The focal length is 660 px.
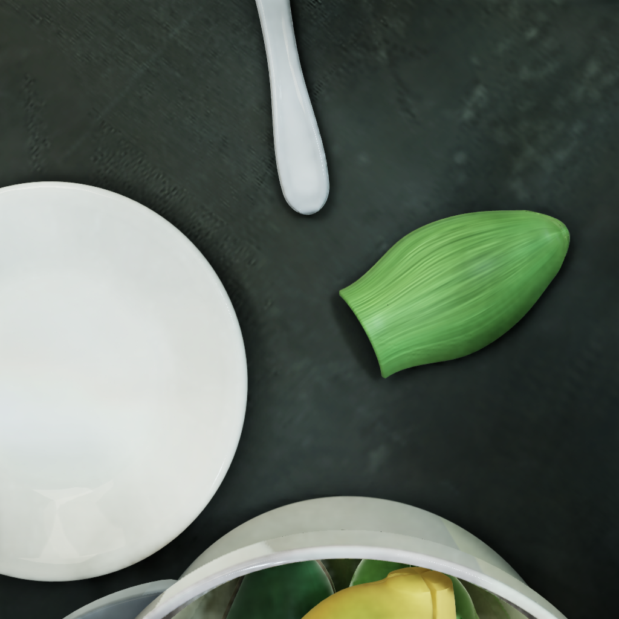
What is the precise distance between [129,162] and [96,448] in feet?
0.25

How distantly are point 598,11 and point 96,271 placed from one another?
14.6 cm

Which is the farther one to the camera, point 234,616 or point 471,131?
point 471,131

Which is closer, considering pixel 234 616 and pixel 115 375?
pixel 234 616

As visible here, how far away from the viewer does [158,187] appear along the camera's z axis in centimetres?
17.6

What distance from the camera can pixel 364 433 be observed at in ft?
0.57

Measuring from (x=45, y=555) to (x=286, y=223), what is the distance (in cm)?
10.6

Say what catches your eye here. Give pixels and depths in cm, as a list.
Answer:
- white toy spoon (298, 124): 16.9 cm

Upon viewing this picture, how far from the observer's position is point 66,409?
17.4cm

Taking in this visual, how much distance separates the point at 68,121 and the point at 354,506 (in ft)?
0.41

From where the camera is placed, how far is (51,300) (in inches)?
6.86

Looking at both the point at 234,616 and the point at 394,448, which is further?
the point at 394,448

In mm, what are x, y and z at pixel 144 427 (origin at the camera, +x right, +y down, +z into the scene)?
(-44, 31, 173)

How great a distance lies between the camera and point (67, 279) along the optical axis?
0.571 feet

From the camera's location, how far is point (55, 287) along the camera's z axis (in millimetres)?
174

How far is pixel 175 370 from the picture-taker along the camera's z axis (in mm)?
172

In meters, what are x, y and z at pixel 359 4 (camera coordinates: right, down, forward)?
(0.013, -0.080, 0.172)

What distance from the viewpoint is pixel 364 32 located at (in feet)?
0.57
